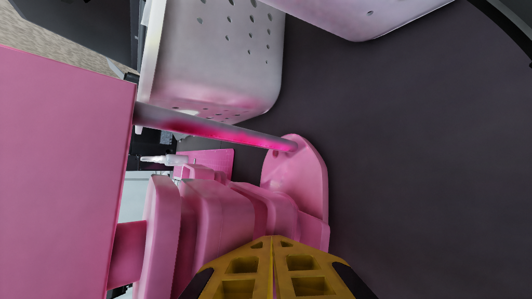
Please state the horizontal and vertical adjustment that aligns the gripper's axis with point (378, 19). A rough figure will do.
6 cm right and 12 cm up.
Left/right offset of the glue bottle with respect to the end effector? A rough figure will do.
24 cm left.
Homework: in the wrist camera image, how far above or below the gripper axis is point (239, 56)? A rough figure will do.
11 cm up.
